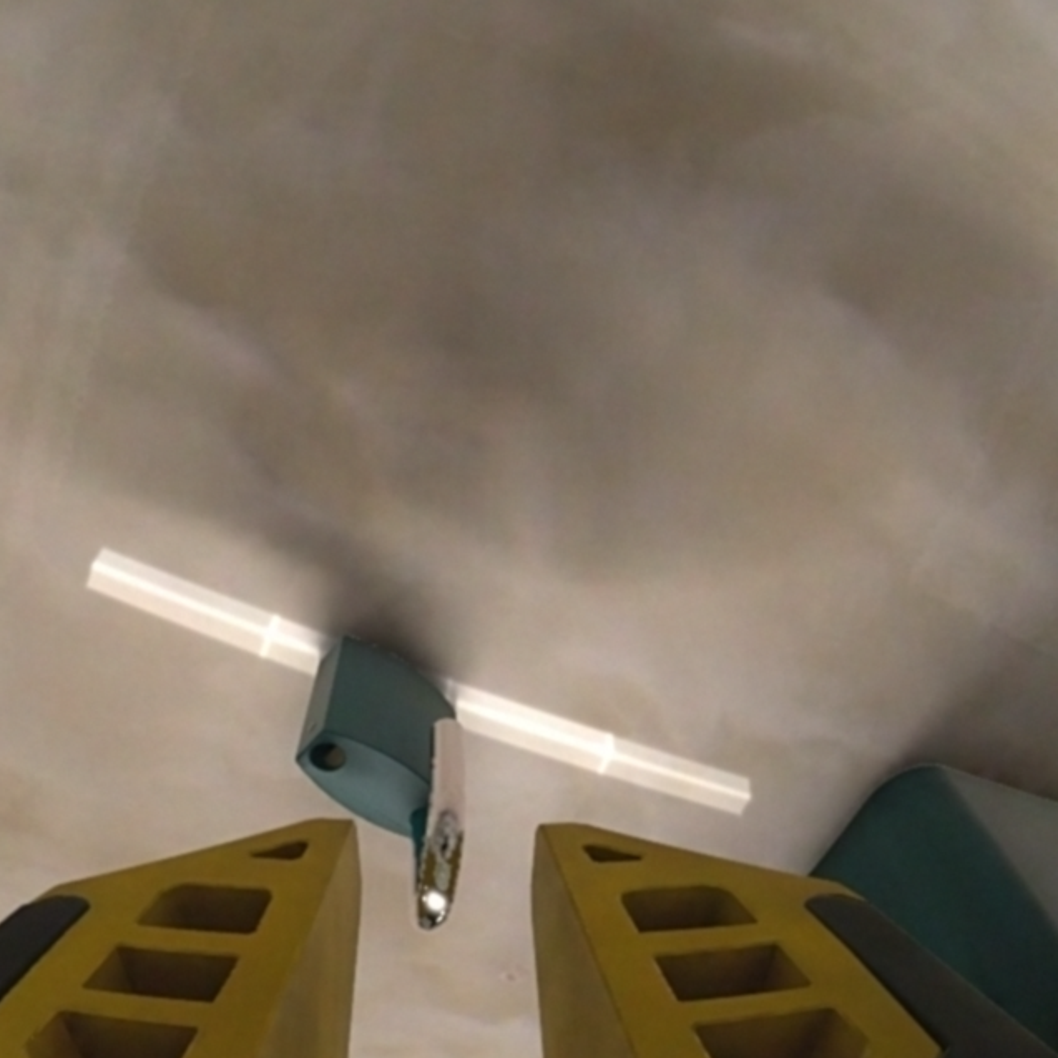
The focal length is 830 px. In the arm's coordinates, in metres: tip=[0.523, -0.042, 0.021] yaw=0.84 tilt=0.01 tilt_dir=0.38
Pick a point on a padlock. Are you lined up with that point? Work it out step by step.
Padlock: at (361, 761)
Going straight down, the gripper lands at: (444, 686)
Error right in the image ≈ -0.011 m
Error up in the image ≈ 0.005 m, after correcting for the viewing angle (in raw pixels, the point is below the landing spot)
Image right, in the arm's axes = (cos(yaw), sin(yaw)) = (cos(0.84), sin(0.84)) = (0.667, 0.745)
Image up, in the arm's axes = (-sin(yaw), cos(yaw)) = (-0.745, 0.667)
Move = error right × image right + error up × image up = -0.011 × (0.667, 0.745) + 0.005 × (-0.745, 0.667) = (-0.011, -0.005) m
Goal = tip + move = (0.523, -0.042) + (-0.011, -0.005) = (0.512, -0.047) m
Length of the move = √((-0.011)² + (-0.005)²) = 0.012 m
Lined up (within 0.02 m)? 0.012 < 0.02, so yes
